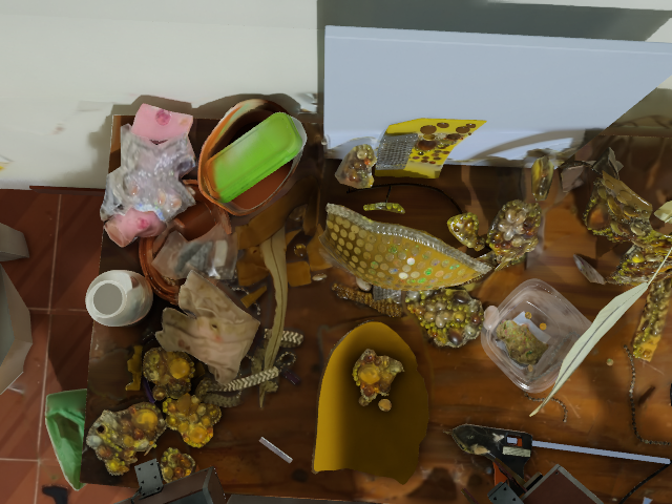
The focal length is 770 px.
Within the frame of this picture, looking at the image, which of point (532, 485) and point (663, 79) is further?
point (532, 485)

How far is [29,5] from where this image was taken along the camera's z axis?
31.87 inches

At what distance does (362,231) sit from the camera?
987 mm

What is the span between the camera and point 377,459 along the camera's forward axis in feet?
3.52

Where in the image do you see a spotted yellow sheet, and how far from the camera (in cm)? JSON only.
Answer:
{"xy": [406, 156], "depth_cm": 102.0}

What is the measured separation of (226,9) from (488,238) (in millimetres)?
444

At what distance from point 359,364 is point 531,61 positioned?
504 mm

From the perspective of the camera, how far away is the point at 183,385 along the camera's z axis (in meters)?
1.08

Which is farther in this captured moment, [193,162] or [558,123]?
[193,162]

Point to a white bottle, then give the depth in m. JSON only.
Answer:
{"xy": [133, 293], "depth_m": 1.009}

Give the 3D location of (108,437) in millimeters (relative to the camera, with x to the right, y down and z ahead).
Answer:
(-315, 257, 1069)

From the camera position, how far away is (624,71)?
29.65 inches

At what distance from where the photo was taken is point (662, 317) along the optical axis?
111.2cm

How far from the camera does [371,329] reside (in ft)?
3.45

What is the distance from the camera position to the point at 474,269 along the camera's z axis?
1022mm

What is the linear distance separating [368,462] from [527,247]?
36.8 centimetres

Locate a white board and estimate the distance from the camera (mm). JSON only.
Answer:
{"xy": [515, 80], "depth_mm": 788}

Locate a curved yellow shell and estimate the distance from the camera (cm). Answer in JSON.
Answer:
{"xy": [389, 442], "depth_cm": 107.9}

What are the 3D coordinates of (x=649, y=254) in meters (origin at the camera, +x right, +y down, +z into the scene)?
(0.379, 0.003, 0.933)

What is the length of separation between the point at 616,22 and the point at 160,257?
0.66 meters

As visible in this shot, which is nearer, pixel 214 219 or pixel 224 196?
pixel 224 196

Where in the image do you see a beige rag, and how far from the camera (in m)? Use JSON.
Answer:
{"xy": [208, 336], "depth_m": 1.064}
